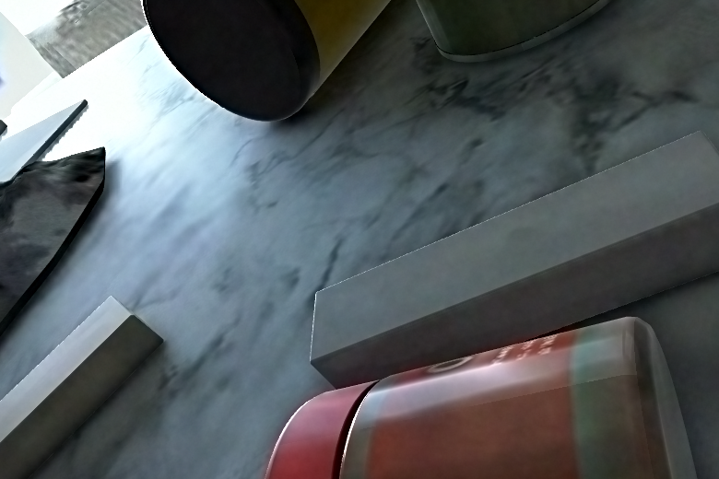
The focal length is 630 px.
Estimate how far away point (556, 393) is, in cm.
7.2
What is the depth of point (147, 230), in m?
0.278
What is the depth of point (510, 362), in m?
0.080
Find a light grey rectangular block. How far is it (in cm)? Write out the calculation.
Pixel: (376, 333)
Opposite edges: (505, 212), (549, 332)
Apparent span = √((549 − 505)² + (332 − 212)²) = 128 px
Physical span ≈ 2.8 cm
Depth = focal length × physical span / apparent span = 630 × 2.8 / 128 = 13.8 cm
